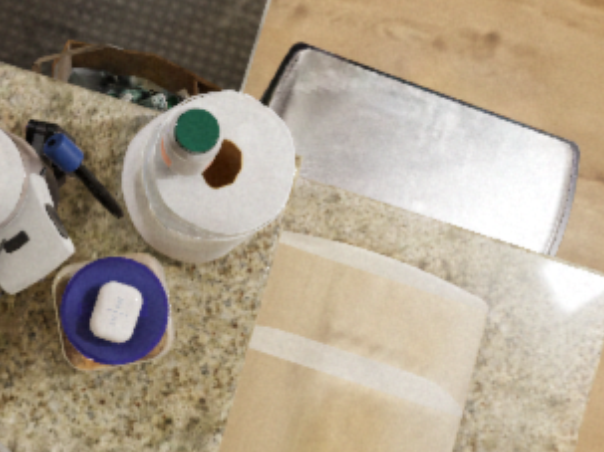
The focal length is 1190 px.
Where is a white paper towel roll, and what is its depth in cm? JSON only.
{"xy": [232, 188], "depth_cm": 114.2}
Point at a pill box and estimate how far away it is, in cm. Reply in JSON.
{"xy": [112, 321], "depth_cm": 121.3}
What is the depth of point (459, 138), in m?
1.783
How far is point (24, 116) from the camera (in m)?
1.411
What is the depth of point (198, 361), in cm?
141.3
